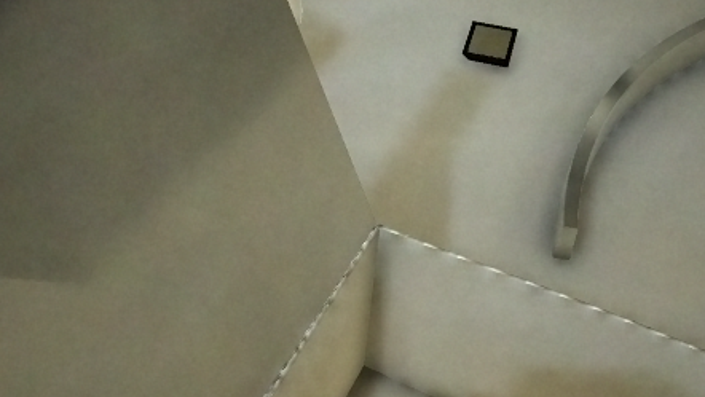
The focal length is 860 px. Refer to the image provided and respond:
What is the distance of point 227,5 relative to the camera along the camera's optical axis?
0.197 meters

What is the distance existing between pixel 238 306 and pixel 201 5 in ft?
0.236

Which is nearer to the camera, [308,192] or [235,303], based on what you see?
[235,303]

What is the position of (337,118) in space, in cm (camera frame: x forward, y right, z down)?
(40.6, -0.7, -3.8)

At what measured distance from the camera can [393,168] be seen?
15.16 inches

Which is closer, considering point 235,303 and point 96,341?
point 96,341

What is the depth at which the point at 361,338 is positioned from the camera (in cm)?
29.2

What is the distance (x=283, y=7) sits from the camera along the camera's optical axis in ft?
0.706

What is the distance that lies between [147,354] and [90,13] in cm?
7.3

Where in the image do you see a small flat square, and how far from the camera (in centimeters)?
[492, 35], 44.9 centimeters

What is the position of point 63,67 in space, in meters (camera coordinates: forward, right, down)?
(0.158, -0.055, -0.025)

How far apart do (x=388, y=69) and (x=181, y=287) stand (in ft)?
0.862

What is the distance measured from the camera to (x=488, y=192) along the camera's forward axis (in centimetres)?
37.7

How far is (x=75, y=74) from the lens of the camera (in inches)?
6.33

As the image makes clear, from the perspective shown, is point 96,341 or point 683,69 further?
point 683,69

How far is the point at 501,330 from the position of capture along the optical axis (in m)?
0.264

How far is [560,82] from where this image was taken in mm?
430

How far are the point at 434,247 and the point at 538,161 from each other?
0.504 ft
